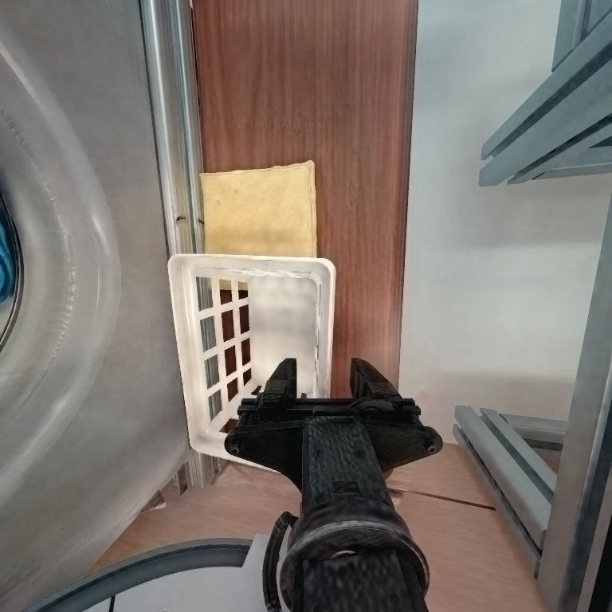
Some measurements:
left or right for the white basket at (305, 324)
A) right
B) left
B

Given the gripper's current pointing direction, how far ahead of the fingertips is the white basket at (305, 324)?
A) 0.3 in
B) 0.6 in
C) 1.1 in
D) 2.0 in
C

